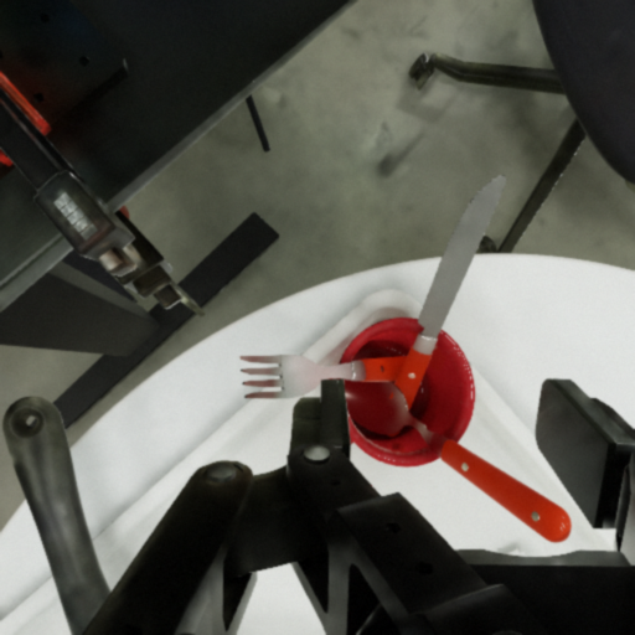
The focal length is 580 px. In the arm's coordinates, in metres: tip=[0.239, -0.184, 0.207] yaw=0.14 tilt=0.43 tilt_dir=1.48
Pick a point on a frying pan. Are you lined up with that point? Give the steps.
Frying pan: at (87, 579)
Where the gripper would land: (340, 389)
Gap right in the image ≈ -0.147 m
Gap up in the image ≈ -0.110 m
Image right, in the arm's axes = (cos(yaw), sin(yaw)) = (cos(0.14), sin(0.14)) = (0.990, 0.140)
Image up, in the arm's axes = (-sin(yaw), cos(yaw)) = (-0.140, 0.990)
Move = gap right * image right + gap up * image up = -0.147 * (0.990, 0.140) + (-0.110) * (-0.140, 0.990) = (-0.130, -0.129) m
Goal = tip + move = (0.239, -0.184) + (-0.130, -0.129) = (0.109, -0.313) m
Length of the move = sqrt((-0.130)^2 + (-0.129)^2) = 0.183 m
Lined up (within 0.02 m)? 0.183 >= 0.02, so no
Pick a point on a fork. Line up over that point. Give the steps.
Fork: at (300, 375)
Where the gripper would land: (340, 389)
Gap right in the image ≈ -0.026 m
Gap up in the image ≈ 0.009 m
Image right, in the arm's axes = (cos(yaw), sin(yaw)) = (cos(0.14), sin(0.14)) = (0.990, 0.140)
Image up, in the arm's axes = (-sin(yaw), cos(yaw)) = (-0.140, 0.990)
Move = gap right * image right + gap up * image up = -0.026 * (0.990, 0.140) + 0.009 * (-0.140, 0.990) = (-0.027, 0.005) m
Goal = tip + move = (0.239, -0.184) + (-0.027, 0.005) = (0.212, -0.179) m
Length of the move = sqrt((-0.027)^2 + 0.005^2) = 0.027 m
Lined up before the move (within 0.02 m)? 0.027 >= 0.02, so no
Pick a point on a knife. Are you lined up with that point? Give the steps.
Knife: at (470, 218)
Where the gripper would land: (340, 389)
Gap right in the image ≈ 0.062 m
Gap up in the image ≈ 0.093 m
Image right, in the arm's axes = (cos(yaw), sin(yaw)) = (cos(0.14), sin(0.14)) = (0.990, 0.140)
Image up, in the arm's axes = (-sin(yaw), cos(yaw)) = (-0.140, 0.990)
Move = gap right * image right + gap up * image up = 0.062 * (0.990, 0.140) + 0.093 * (-0.140, 0.990) = (0.048, 0.101) m
Goal = tip + move = (0.239, -0.184) + (0.048, 0.101) = (0.287, -0.083) m
Length of the move = sqrt(0.048^2 + 0.101^2) = 0.112 m
Lined up (within 0.02 m)? 0.112 >= 0.02, so no
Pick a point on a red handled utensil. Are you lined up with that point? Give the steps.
Red handled utensil: at (547, 525)
Where the gripper would land: (340, 389)
Gap right in the image ≈ 0.089 m
Gap up in the image ≈ -0.062 m
Image right, in the arm's axes = (cos(yaw), sin(yaw)) = (cos(0.14), sin(0.14)) = (0.990, 0.140)
Image up, in the arm's axes = (-sin(yaw), cos(yaw)) = (-0.140, 0.990)
Move = gap right * image right + gap up * image up = 0.089 * (0.990, 0.140) + (-0.062) * (-0.140, 0.990) = (0.097, -0.049) m
Goal = tip + move = (0.239, -0.184) + (0.097, -0.049) = (0.336, -0.233) m
Length of the move = sqrt(0.097^2 + (-0.049)^2) = 0.109 m
Lined up (within 0.02 m)? 0.109 >= 0.02, so no
